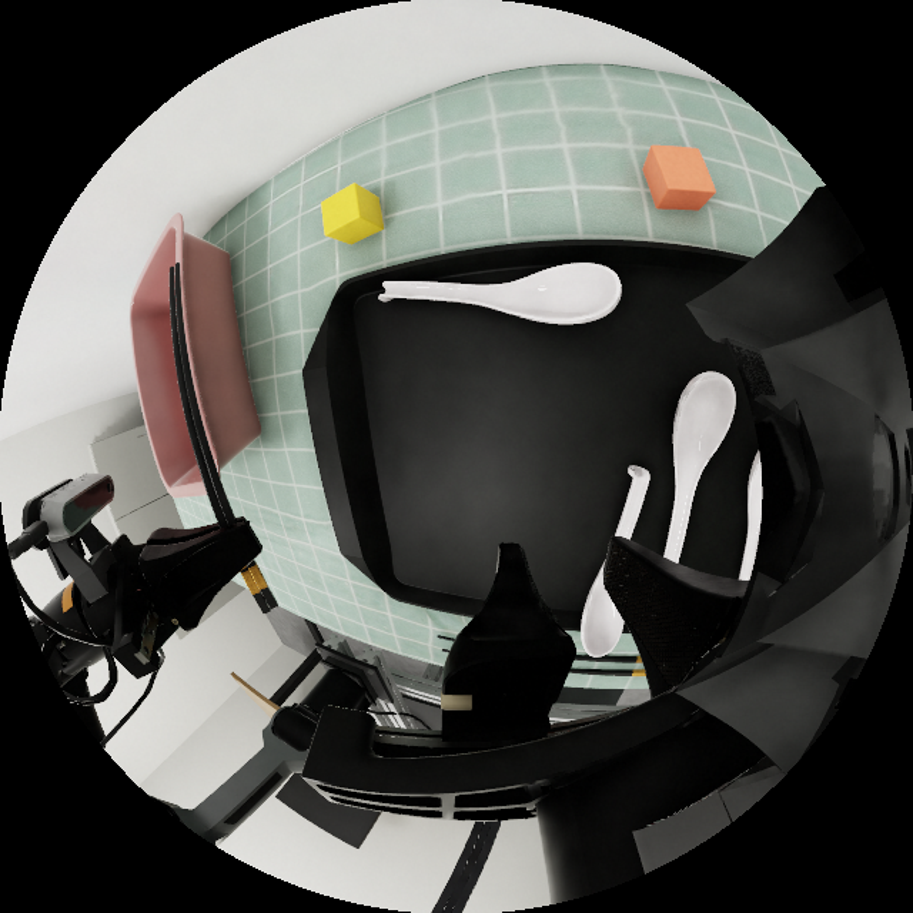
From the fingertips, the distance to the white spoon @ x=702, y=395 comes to 13 cm.
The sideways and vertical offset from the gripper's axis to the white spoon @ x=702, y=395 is 10 cm right and 7 cm up.
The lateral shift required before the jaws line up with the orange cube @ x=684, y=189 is 8 cm right.
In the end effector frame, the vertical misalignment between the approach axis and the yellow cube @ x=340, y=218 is 19 cm up.
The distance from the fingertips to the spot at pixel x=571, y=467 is 9 cm.
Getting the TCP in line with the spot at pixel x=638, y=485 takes 7 cm right and 1 cm up.
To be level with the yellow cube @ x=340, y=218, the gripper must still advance 10 cm.
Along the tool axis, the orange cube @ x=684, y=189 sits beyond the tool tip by 2 cm.
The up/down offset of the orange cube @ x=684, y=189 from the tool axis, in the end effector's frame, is 19 cm up.
